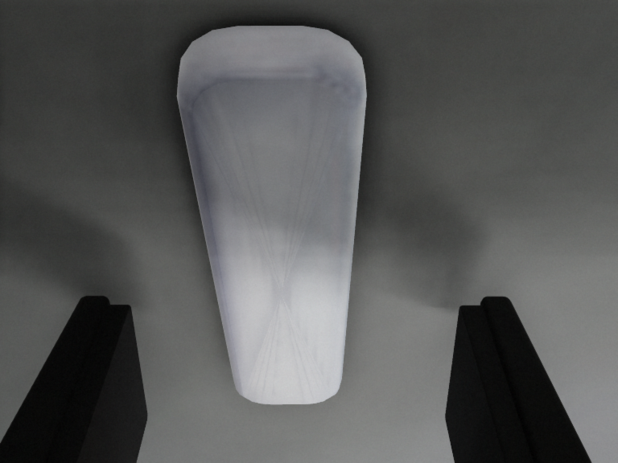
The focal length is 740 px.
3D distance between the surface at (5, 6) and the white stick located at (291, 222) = 4.0 cm.
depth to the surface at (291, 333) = 11.9 cm.
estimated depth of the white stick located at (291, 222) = 9.4 cm.
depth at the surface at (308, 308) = 11.2 cm.
